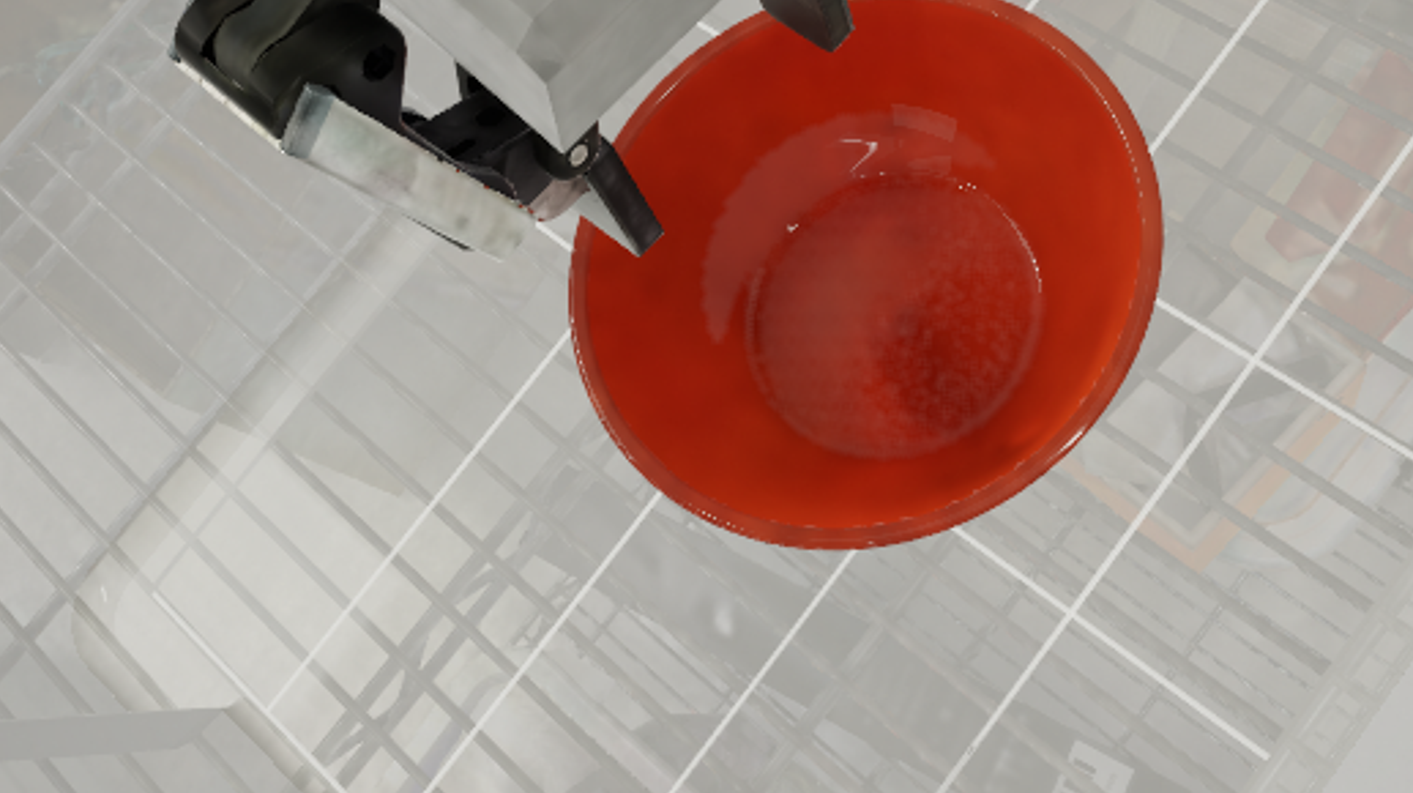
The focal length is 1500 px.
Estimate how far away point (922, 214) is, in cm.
44.7
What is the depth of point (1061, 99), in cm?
40.5
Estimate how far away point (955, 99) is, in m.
0.434
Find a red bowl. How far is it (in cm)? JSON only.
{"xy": [810, 318], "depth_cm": 44.5}
